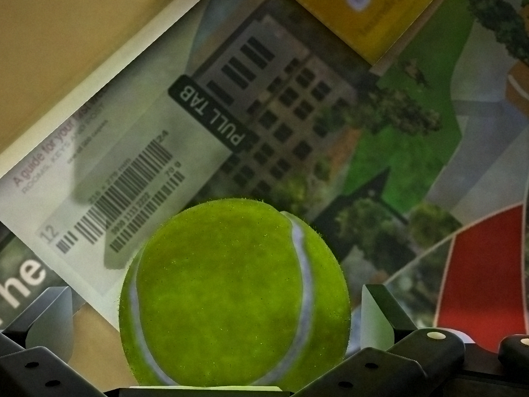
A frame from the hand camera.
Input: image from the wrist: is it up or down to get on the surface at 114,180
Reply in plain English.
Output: Per the wrist feed, pointing the jaws at the surface at 114,180 needs a move up.
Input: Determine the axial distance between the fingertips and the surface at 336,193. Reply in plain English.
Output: Measured along the approach axis, the fingertips are short of the surface at 336,193 by 0.9 inches.
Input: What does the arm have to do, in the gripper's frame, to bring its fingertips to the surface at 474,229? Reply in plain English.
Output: Expressed in the hand's own frame, the displacement to the surface at 474,229 is 3.6 inches right, 0.8 inches up and 0.8 inches forward.
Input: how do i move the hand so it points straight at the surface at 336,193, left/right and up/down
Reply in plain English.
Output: Pointing the fingers straight at the surface at 336,193 calls for a shift of 1.6 inches right and 1.3 inches up.
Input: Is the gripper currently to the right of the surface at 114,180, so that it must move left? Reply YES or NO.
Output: YES
